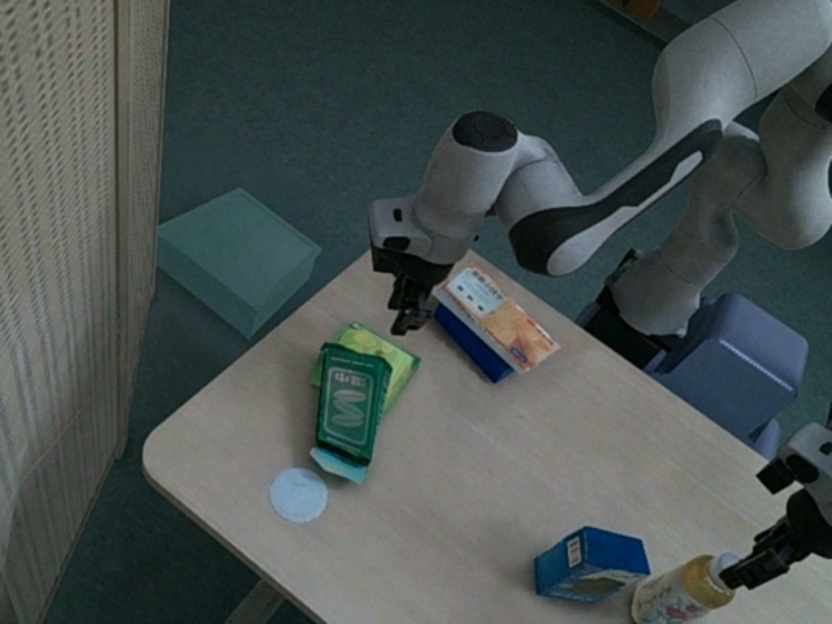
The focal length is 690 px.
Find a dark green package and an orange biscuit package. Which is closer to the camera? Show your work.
Dark green package: at (345, 453), depth ~ 92.1 cm
Orange biscuit package: at (492, 307), depth ~ 114.1 cm
Depths: 92.1 < 114.1
Answer: dark green package
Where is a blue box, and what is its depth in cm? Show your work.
Position in the image: (577, 579)
Edge pixels: (535, 591), (640, 539)
Apparent size = sqrt((640 - 535)**2 + (591 - 539)**2) = 117 px
True size ~ 16.0 cm
Depth = focal length * true size / apparent size = 690 * 16.0 / 117 = 94.4 cm
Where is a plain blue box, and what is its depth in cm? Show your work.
Position in the image: (443, 315)
Edge pixels: (436, 309), (504, 376)
Apparent size = sqrt((504 - 436)**2 + (376 - 309)**2) = 95 px
True size ~ 16.1 cm
Depth = focal length * true size / apparent size = 690 * 16.1 / 95 = 116.9 cm
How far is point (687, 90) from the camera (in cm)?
73.4
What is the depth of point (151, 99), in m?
1.253
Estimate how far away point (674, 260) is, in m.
1.217
